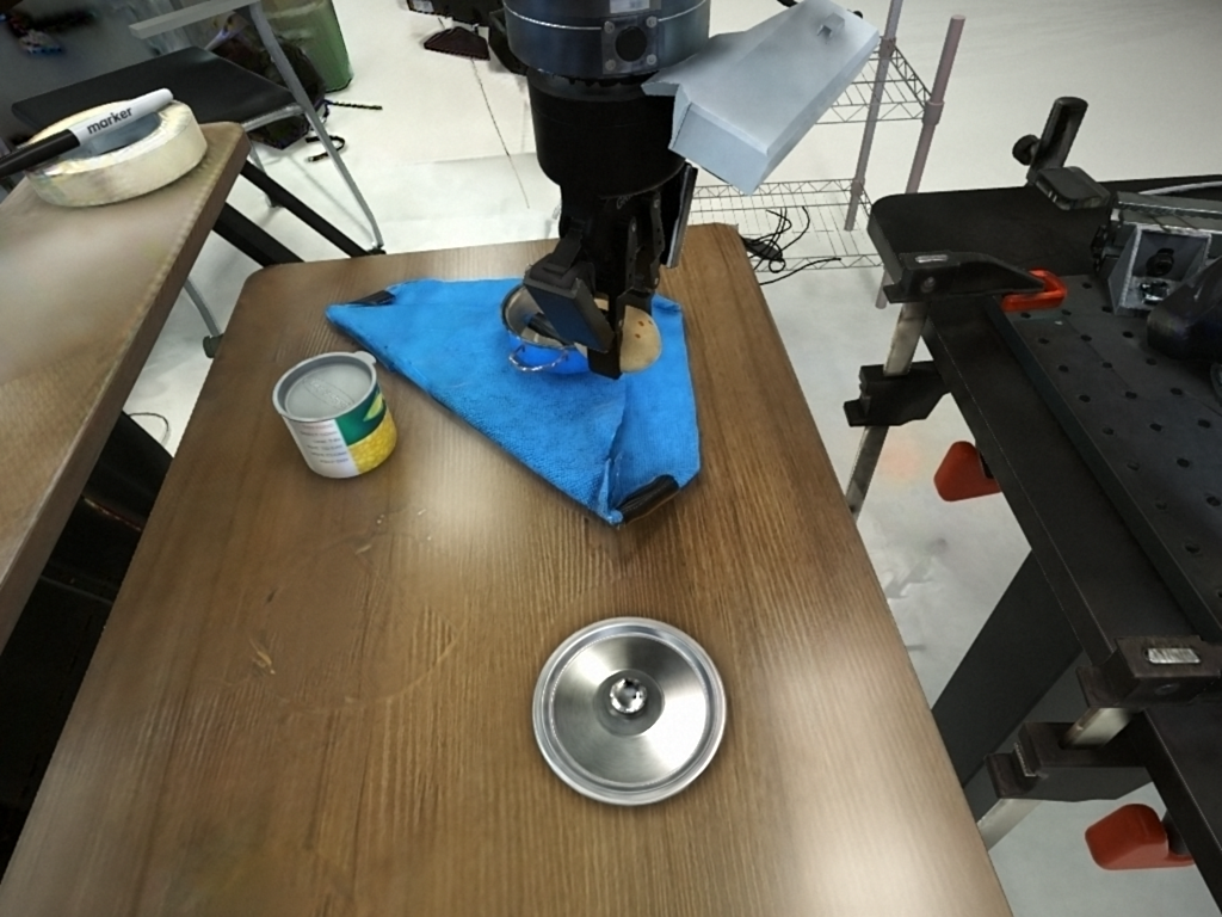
How wide do my fingers need to spread to hold the silver pot lid at (668, 701), in centimetres? Reply in plain English.
The span of the silver pot lid at (668, 701) from edge to edge is 9.9 cm.
Can you tell how far the silver pot lid at (668, 701) is from the camera, in centimetres? Reply in plain English.
The z-distance from the camera to the silver pot lid at (668, 701) is 37.8 cm.
